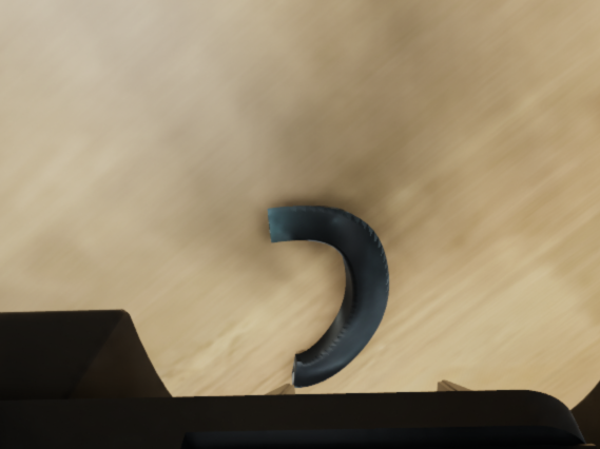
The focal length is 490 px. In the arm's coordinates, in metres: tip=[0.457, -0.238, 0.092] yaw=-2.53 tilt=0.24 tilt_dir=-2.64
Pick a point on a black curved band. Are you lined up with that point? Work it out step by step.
Black curved band: pixel (360, 275)
Where the gripper would land: (327, 279)
Error right in the picture: about 0.010 m
Error up in the picture: about 0.009 m
Picture right, in the arm's axes = (cos(yaw), sin(yaw)) = (cos(-2.53), sin(-2.53)) = (-0.819, -0.574)
Picture up, in the arm's axes = (-sin(yaw), cos(yaw)) = (0.574, -0.819)
Move = error right * picture right + error up * picture up = 0.010 * (-0.819, -0.574) + 0.009 * (0.574, -0.819) = (-0.003, -0.013) m
Target = tip + move = (0.457, -0.238) + (-0.003, -0.013) = (0.454, -0.251) m
Distance to move = sqrt((-0.003)^2 + (-0.013)^2) = 0.013 m
Lined up (within 0.02 m)? 0.013 < 0.02, so yes
